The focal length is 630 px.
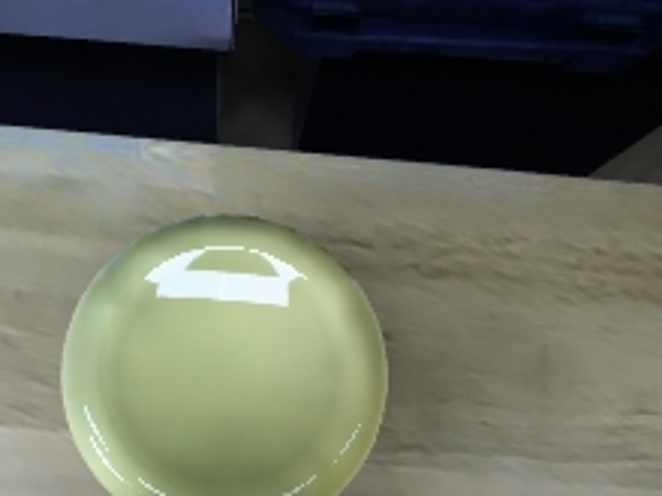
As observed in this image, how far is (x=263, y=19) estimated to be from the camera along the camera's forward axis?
0.606 metres

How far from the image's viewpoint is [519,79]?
2.443 feet

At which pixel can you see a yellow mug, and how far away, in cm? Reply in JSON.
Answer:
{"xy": [221, 422], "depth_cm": 14.9}

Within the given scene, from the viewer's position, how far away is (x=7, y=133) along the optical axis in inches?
9.67

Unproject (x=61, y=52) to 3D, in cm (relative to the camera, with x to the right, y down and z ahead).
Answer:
(-30.7, -21.4, 69.8)

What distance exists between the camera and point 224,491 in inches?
5.60

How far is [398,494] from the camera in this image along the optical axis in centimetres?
23.3

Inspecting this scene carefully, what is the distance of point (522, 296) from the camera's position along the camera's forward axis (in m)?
0.263

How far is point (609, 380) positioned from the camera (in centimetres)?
26.0

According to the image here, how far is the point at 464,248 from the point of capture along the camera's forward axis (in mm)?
265
